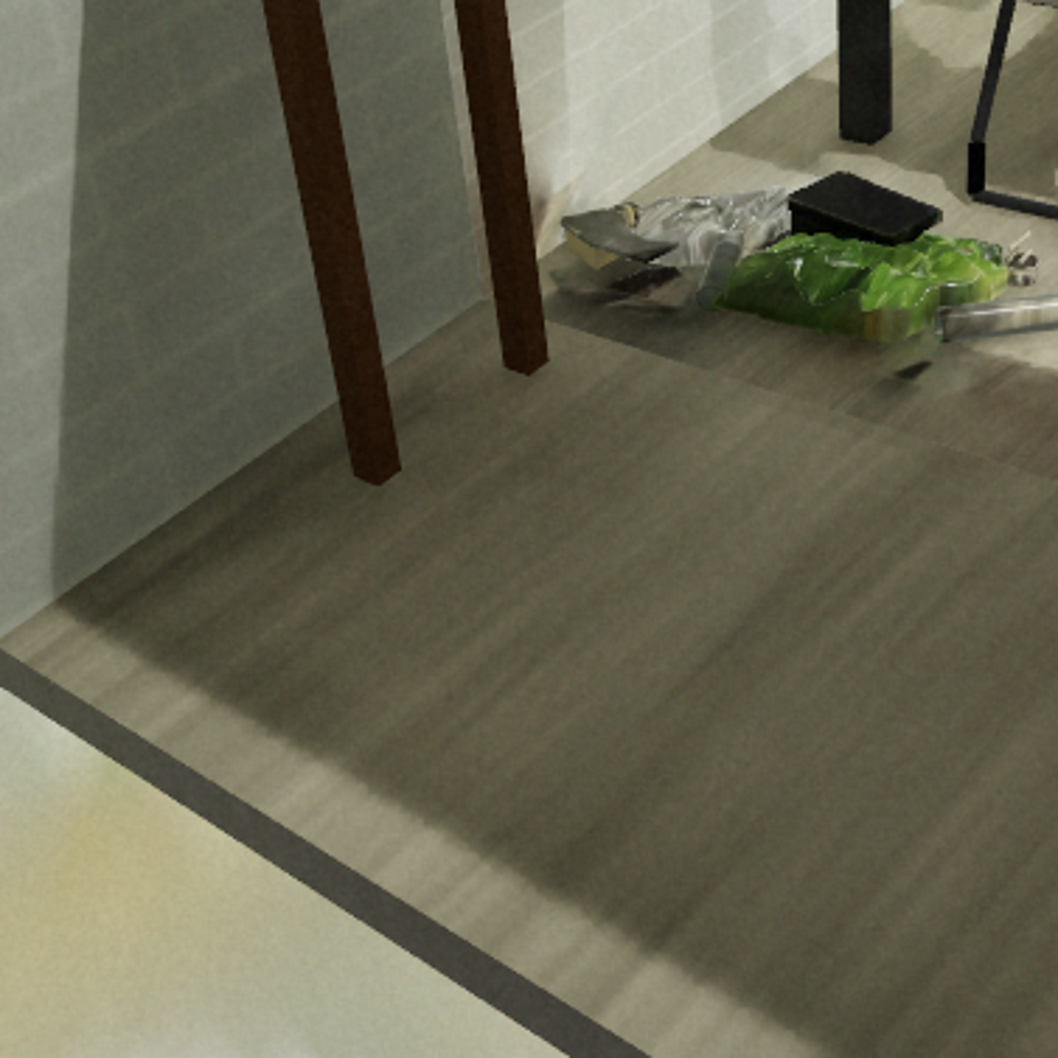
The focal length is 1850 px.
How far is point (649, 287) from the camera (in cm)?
201.8
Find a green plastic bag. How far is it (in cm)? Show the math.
Pixel: (933, 268)
Endpoints: (727, 290), (1007, 284)
Size in pixels = √((1007 - 727)² + (290 - 284)²) = 280 px
Real size ≈ 27.8 cm
Distance from the camera = focal length · real size / size in pixels = 1850 · 27.8 / 280 = 183.7 cm
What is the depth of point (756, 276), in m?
1.960
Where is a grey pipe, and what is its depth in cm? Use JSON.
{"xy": [1011, 310], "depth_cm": 181.4}
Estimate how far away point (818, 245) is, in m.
1.974
